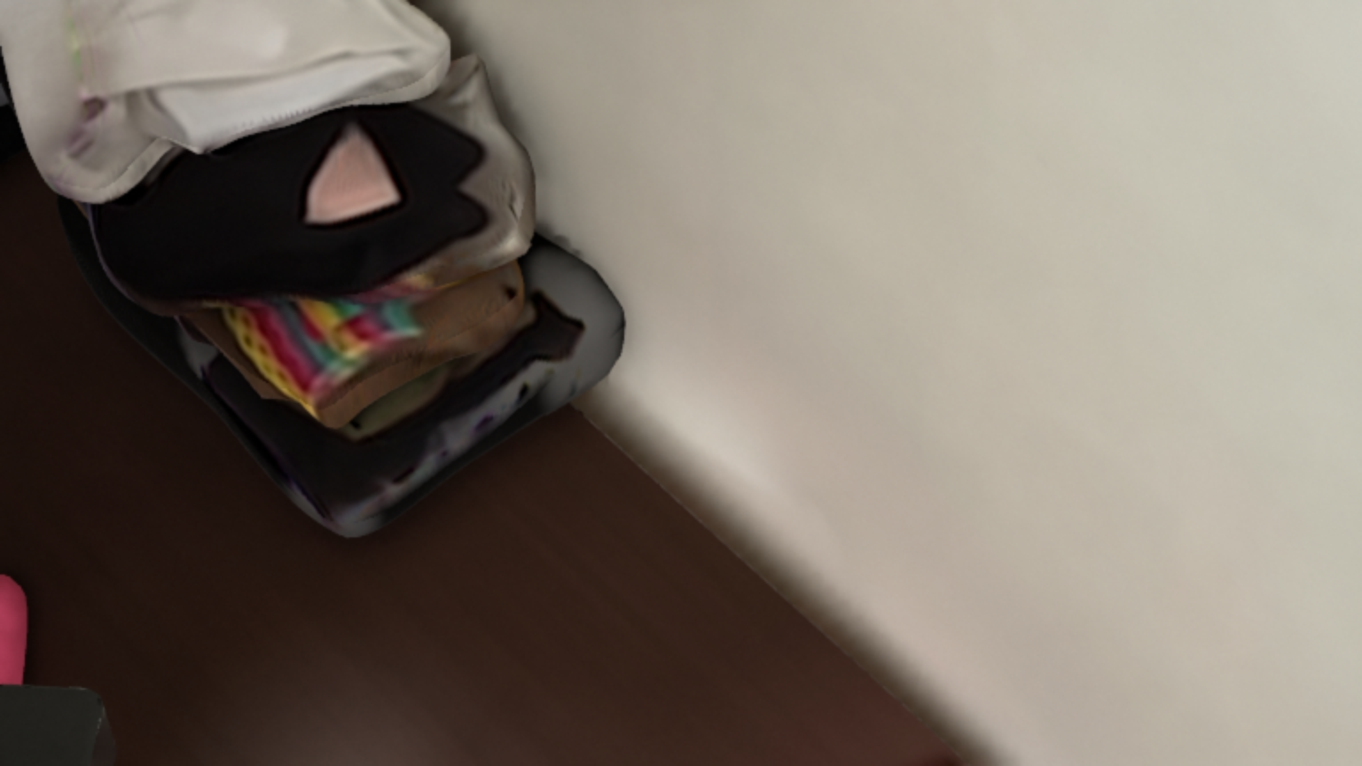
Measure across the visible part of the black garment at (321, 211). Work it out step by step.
Actual span ~ 18.9 cm
Opposite edges: (110, 278), (524, 148)
Span in the image = sqrt((524 - 110)**2 + (278 - 148)**2) = 434 px
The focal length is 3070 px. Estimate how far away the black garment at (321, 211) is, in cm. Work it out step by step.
Depth = focal length * actual span / span in the image = 3070 * 18.9 / 434 = 133.7 cm
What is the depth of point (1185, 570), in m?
1.14
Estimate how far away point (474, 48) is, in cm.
138.4
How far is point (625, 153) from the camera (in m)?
1.32
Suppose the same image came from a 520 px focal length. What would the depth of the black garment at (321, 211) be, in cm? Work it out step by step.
Depth = focal length * actual span / span in the image = 520 * 18.9 / 434 = 22.6 cm
